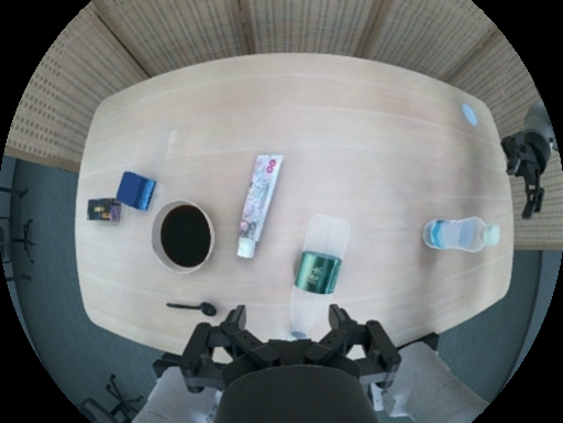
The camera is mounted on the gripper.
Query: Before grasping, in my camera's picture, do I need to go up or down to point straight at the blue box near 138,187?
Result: Up
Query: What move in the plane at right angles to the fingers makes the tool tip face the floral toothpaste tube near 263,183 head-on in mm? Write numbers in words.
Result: Thirty-six millimetres to the left; one hundred fifty-three millimetres up
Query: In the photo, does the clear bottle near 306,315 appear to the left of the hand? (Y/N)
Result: N
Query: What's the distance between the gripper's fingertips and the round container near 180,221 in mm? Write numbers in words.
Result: Two hundred twenty-eight millimetres
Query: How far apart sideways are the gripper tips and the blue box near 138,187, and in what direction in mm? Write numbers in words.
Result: Two hundred seventy-three millimetres to the left
